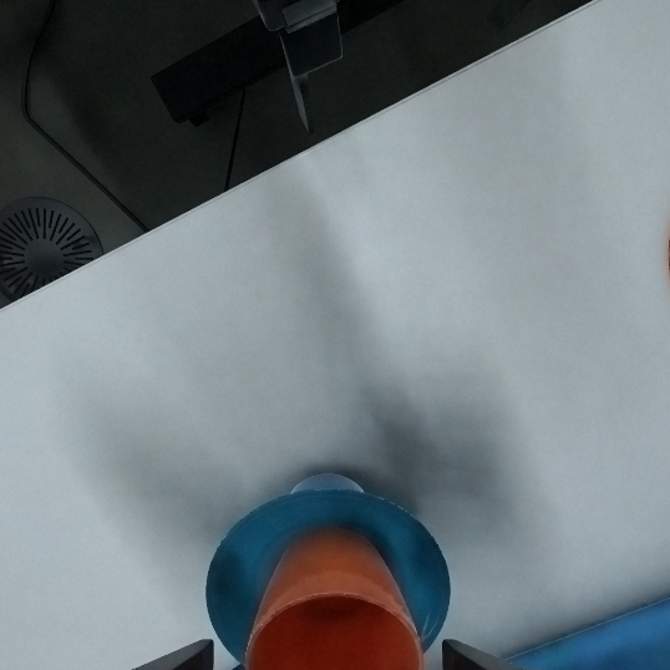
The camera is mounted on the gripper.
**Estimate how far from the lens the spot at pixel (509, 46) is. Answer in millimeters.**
180 mm

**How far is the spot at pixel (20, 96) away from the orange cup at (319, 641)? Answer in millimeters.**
942 mm

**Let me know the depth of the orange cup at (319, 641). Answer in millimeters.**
186 mm

